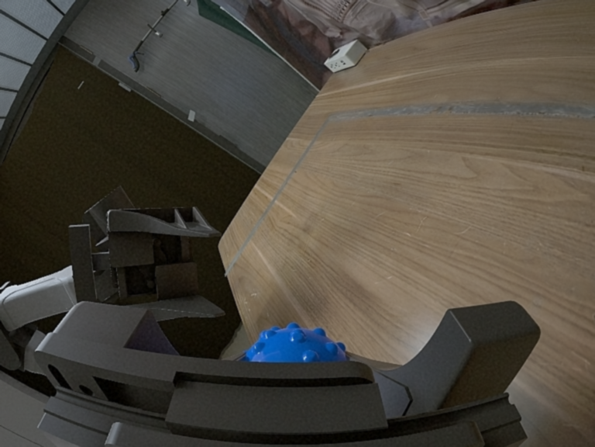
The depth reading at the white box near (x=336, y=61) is 79.0 cm.
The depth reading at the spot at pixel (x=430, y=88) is 41.9 cm.
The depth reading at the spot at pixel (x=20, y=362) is 30.3 cm.
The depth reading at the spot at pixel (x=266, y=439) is 3.1 cm.
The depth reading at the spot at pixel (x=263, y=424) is 3.2 cm.
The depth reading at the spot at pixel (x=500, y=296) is 20.1 cm.
